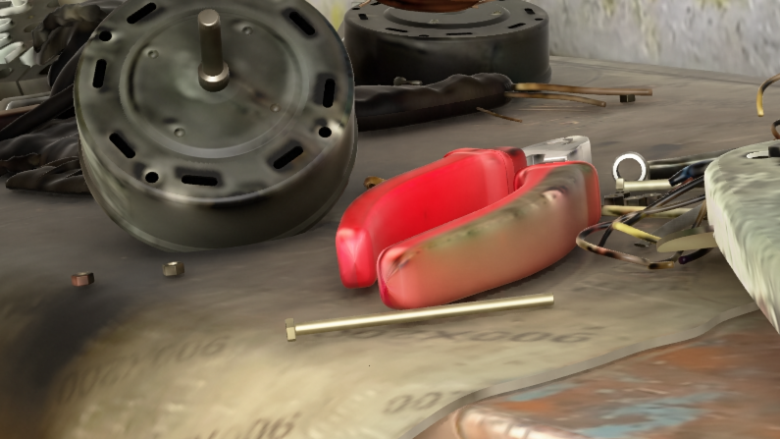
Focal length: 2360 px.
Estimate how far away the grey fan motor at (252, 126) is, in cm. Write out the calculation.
Actual size ~ 9.0 cm
Edge pixels: (77, 126), (356, 126)
Apparent size = 356 - 77 = 279 px
Depth = focal length * actual size / apparent size = 2360 * 9.0 / 279 = 76.1 cm
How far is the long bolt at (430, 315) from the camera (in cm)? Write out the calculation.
Actual size ~ 7.3 cm
Edge pixels: (286, 330), (554, 303)
Apparent size = sqrt((554 - 286)**2 + (330 - 303)**2) = 269 px
Depth = focal length * actual size / apparent size = 2360 * 7.3 / 269 = 64.0 cm
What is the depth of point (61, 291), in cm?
74.2
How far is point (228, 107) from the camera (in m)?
0.765
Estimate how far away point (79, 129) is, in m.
0.763
